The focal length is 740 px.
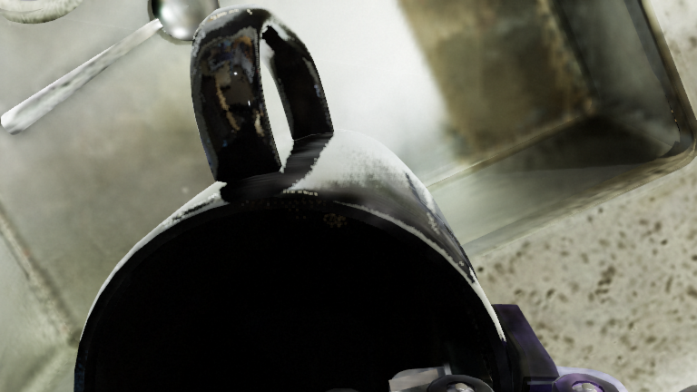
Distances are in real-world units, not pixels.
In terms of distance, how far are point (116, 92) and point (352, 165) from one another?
34.7 cm

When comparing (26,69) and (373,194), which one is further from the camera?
(26,69)

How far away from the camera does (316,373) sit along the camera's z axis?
23.7 cm

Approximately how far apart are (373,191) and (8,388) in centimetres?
37.6

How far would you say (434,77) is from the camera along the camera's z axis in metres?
0.464

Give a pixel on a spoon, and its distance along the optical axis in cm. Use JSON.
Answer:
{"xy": [185, 18], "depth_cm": 45.9}

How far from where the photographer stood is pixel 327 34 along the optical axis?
0.461 m

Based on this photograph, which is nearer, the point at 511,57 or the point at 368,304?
the point at 368,304

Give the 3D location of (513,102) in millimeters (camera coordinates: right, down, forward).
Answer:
(104, -58, 465)

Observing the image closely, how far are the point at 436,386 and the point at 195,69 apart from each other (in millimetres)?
77

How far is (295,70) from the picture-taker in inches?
9.28

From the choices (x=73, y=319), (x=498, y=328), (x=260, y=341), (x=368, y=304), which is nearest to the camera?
(x=498, y=328)

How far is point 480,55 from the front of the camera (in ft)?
1.506

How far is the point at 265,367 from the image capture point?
0.752 ft

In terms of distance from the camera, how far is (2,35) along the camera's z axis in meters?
0.472

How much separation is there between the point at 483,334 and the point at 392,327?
0.369 ft

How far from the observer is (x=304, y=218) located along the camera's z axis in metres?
0.297

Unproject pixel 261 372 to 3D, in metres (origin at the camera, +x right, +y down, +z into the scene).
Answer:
(-0.026, 0.054, 0.226)
